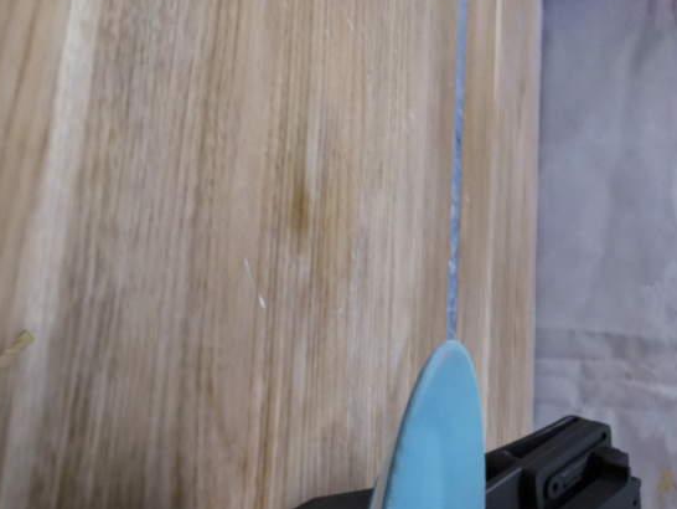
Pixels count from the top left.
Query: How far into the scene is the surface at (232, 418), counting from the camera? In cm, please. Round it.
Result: 29 centimetres.
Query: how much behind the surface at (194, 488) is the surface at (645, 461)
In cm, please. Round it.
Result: By about 44 centimetres.
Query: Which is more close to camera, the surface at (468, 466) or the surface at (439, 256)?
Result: Closer: the surface at (468, 466)
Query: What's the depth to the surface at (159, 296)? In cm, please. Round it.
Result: 25 centimetres, roughly.
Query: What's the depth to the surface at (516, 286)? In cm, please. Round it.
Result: The surface at (516, 286) sits about 70 centimetres away.
